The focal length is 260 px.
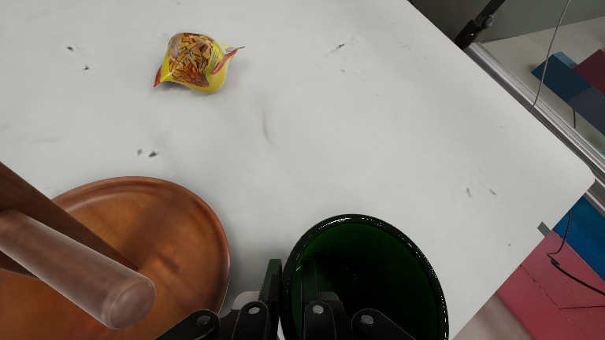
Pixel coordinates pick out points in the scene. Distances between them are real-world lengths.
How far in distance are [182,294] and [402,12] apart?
2.010ft

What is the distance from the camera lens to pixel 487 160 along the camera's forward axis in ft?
1.193

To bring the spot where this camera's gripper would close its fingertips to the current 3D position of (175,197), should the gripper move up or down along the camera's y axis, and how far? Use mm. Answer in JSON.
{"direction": "up", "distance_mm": 39}

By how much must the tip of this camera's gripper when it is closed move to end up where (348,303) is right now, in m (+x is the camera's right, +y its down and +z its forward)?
(0.042, 0.042, 0.048)

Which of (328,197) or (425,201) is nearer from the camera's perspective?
(328,197)

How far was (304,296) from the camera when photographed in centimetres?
11.9

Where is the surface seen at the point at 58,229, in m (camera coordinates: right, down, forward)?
(-0.091, 0.022, 0.097)

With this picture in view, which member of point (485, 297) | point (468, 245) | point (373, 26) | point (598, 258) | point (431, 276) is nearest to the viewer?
point (431, 276)

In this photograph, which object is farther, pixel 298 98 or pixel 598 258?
pixel 598 258

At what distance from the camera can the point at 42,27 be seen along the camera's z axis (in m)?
0.287

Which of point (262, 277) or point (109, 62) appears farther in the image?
point (109, 62)

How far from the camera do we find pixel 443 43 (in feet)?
1.675

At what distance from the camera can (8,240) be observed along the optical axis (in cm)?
6.4

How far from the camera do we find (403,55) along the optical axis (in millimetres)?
450

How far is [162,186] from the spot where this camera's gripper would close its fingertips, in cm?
13.2

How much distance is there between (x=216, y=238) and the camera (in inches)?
7.96

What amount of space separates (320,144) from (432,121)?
189 millimetres

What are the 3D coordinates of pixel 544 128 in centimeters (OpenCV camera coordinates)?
(41.5, -7.1, 44.4)

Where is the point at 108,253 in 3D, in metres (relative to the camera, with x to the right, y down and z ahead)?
(-0.102, 0.043, 0.136)

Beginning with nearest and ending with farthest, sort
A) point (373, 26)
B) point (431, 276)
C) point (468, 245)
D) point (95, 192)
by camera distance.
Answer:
point (431, 276) < point (95, 192) < point (468, 245) < point (373, 26)

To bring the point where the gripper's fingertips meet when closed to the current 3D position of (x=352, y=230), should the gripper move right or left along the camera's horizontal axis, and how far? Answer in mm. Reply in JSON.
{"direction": "right", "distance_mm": 38}

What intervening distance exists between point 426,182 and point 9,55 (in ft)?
1.524

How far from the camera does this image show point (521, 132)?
1.378 feet

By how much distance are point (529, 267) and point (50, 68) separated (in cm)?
112.4

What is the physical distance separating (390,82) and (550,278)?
30.97 inches

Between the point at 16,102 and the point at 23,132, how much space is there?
0.037m

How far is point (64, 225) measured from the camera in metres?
0.099
